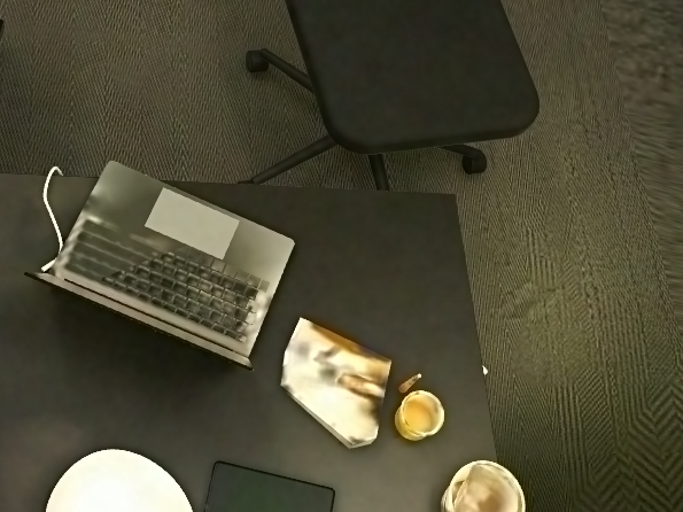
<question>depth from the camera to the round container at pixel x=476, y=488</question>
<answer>1.5 metres.</answer>
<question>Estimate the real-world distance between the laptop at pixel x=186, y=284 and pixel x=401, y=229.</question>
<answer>0.4 metres.</answer>
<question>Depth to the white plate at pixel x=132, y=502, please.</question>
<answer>1.5 metres.</answer>
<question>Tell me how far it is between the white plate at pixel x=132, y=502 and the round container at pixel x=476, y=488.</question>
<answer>0.5 metres.</answer>
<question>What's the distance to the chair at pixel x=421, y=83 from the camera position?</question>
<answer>2.2 metres.</answer>
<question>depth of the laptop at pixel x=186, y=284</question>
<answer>1.6 metres.</answer>
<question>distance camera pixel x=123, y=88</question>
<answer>2.6 metres.</answer>
